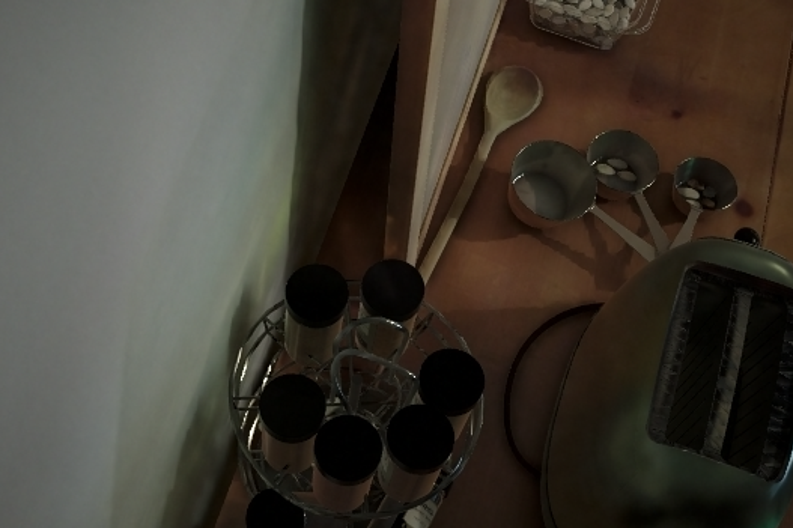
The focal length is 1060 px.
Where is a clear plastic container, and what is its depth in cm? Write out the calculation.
Position in the image: (543, 12)
Edge pixels: (534, 24), (651, 24)
Span in the image = 651 − 534 = 117 px
Actual span ≈ 12.5 cm
Depth = focal length × actual span / span in the image = 1060 × 12.5 / 117 = 113.2 cm
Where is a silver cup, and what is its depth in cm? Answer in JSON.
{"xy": [542, 190], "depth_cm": 103.4}
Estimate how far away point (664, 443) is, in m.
0.741
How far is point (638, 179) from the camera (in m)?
1.047
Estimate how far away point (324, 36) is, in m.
0.726
